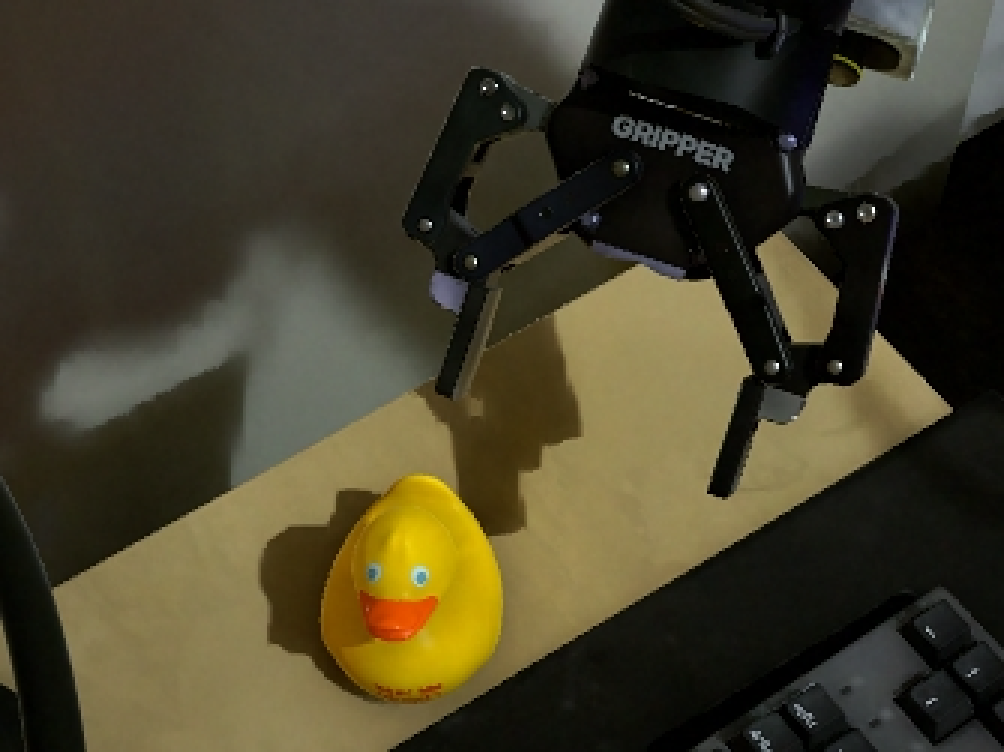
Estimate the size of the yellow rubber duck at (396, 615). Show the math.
True size ≈ 6.9 cm
Opposite edges: (342, 670), (482, 530)
Size in the image = √((482 - 342)² + (670 - 530)²) = 198 px
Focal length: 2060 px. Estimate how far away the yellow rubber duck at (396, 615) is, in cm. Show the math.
Depth = focal length × true size / size in the image = 2060 × 6.9 / 198 = 71.8 cm
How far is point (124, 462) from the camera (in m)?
1.337
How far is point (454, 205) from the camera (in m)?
0.677
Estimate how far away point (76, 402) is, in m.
1.262
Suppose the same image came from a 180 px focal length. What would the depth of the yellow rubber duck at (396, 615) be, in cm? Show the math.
Depth = focal length × true size / size in the image = 180 × 6.9 / 198 = 6.3 cm
